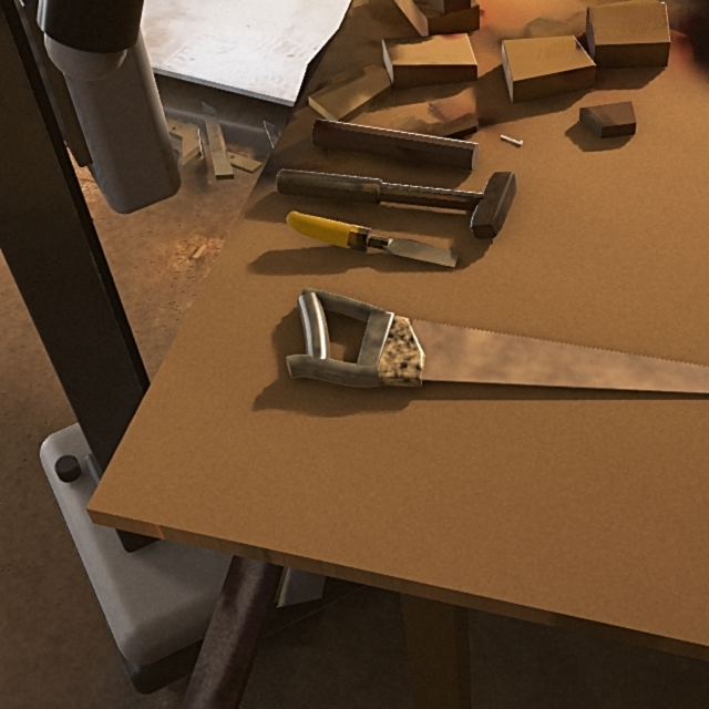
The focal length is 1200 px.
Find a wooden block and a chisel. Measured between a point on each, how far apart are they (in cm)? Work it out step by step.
Wooden block: at (418, 54), depth ≈ 165.1 cm
Chisel: at (326, 235), depth ≈ 145.7 cm
Gap in the image plane ≈ 29.4 cm
Depth gap = 165.1 − 145.7 = 19.4 cm
Total distance = √(gap in the image plane² + depth gap²) = √(29.4² + 19.4²) = 35.2 cm
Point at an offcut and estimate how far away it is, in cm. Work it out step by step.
Location: (607, 124)
Edges: (584, 124), (634, 117)
Size in the image = √((634 − 584)² + (124 − 117)²) = 50 px
Real size ≈ 6.4 cm
Depth = focal length × real size ÷ size in the image = 1200 × 6.4 ÷ 50 = 153.6 cm
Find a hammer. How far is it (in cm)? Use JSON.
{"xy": [492, 196], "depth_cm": 146.6}
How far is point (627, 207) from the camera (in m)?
1.478
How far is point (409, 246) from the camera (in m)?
1.454
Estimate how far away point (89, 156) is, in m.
1.379
